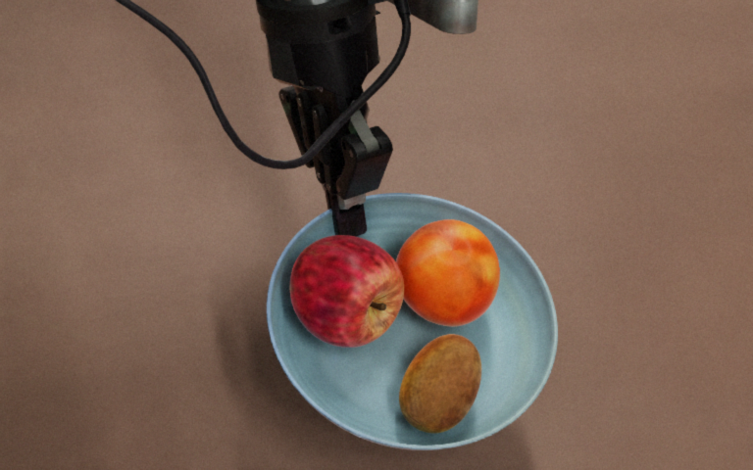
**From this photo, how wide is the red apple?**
about 7.5 centimetres

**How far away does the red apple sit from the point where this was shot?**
about 108.3 centimetres

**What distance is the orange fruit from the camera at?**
about 110.2 centimetres

